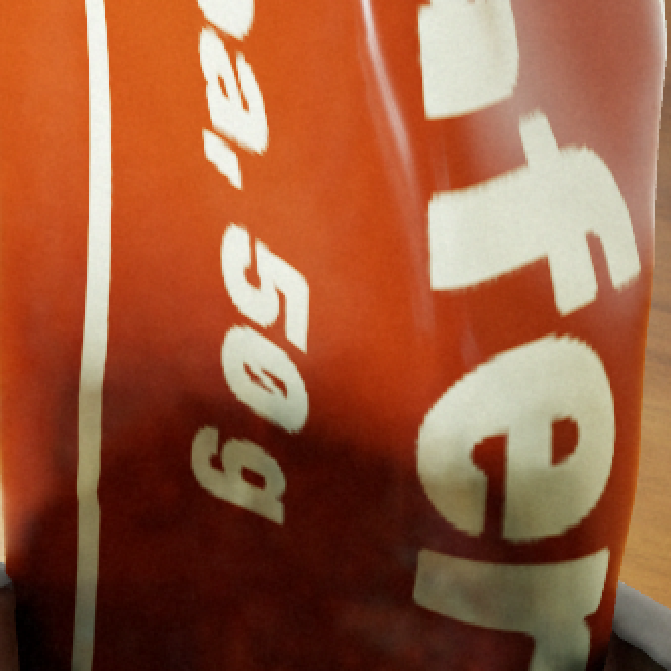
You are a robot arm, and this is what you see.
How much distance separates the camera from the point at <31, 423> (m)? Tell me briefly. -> Somewhere near 0.067 m.
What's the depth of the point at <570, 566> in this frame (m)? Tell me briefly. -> 0.057 m from the camera.
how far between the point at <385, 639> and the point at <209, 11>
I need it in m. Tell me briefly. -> The distance is about 0.036 m.
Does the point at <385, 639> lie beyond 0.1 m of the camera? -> nope
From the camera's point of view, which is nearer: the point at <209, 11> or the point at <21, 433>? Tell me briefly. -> It looks like the point at <209, 11> is nearer.
